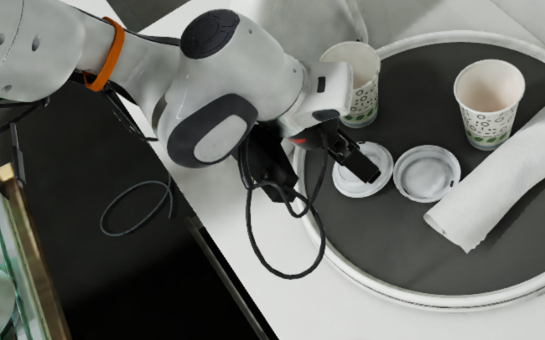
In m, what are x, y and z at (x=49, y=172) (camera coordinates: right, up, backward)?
(-0.709, -0.010, -2.386)

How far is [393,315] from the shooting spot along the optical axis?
0.99m

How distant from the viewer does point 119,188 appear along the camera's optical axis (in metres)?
2.29

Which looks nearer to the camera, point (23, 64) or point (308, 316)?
point (23, 64)

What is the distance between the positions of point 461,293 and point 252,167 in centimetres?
31.6

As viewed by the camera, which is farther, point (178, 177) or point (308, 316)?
point (178, 177)

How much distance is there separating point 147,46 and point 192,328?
124.9cm

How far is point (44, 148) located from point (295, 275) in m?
1.76

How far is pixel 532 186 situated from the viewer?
100.1cm

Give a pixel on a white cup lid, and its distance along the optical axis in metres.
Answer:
[434, 173], 1.063 metres

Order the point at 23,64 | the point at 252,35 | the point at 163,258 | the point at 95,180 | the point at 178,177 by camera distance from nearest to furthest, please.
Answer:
the point at 23,64 → the point at 252,35 → the point at 178,177 → the point at 163,258 → the point at 95,180

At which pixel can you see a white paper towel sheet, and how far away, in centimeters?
(521, 172), 98.9 centimeters

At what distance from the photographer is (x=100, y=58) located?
84.7 centimetres

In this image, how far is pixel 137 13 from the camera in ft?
5.41

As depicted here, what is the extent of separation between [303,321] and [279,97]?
331 mm

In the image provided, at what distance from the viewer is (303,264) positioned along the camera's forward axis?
106.2 centimetres

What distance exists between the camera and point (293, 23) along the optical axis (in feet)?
3.57

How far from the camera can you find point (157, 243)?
2.16 m

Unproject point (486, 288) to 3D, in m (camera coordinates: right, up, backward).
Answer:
(0.276, -0.153, -0.962)
